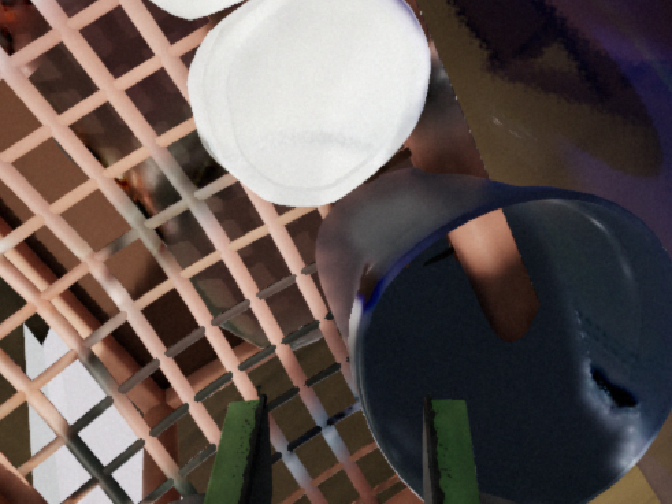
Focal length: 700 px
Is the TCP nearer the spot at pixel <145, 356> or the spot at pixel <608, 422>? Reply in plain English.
In the comparison of the spot at pixel <145, 356> and the spot at pixel <608, 422>, the gripper's nearest is the spot at pixel <608, 422>.
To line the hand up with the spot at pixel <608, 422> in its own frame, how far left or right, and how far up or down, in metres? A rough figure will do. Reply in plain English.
The in-plane displacement from the gripper axis to the spot at pixel <608, 422> amounts to 0.07m right and 0.03m down.
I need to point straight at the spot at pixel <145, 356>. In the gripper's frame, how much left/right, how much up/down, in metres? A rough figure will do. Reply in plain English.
In gripper coordinates, pointing the fingers straight at the spot at pixel <145, 356> calls for a shift of 0.12m left and 0.12m down.
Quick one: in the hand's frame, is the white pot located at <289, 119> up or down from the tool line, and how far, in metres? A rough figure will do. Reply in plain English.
To line the gripper up with the white pot located at <289, 119> in its own frame, it must move 0.06m up.
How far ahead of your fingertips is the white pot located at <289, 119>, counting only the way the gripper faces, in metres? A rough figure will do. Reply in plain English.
The gripper's remaining advance to be level with the white pot located at <289, 119> is 0.05m.
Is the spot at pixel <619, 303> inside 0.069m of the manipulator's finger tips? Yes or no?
no
